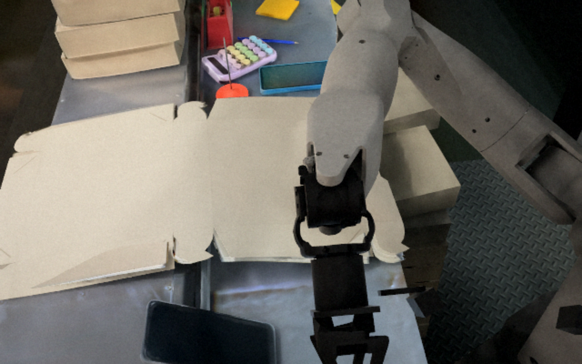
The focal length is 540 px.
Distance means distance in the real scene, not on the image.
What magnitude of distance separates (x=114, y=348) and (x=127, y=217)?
0.677ft

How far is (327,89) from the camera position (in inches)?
27.85

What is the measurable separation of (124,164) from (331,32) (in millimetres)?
593

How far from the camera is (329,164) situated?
578mm

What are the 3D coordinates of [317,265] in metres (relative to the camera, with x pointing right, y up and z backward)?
(0.028, -0.088, -0.572)

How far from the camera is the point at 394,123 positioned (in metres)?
1.143

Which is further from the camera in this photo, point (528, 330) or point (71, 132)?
point (528, 330)

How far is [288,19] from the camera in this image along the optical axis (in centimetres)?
129.3

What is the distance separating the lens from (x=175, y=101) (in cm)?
105.6

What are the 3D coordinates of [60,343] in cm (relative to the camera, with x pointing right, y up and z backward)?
(-30.7, -21.5, -72.4)

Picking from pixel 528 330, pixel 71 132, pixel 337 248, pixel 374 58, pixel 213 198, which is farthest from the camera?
pixel 528 330

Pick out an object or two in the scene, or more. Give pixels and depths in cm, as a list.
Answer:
- small box (149, 35): 106.1 cm
- blue rimmed slab (312, 72): 113.2 cm

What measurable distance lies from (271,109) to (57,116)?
1.356 feet

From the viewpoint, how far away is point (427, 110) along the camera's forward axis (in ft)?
3.775

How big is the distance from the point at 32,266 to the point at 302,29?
2.557 ft

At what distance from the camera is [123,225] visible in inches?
32.56

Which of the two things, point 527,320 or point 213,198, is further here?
point 527,320

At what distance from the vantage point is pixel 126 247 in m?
0.801
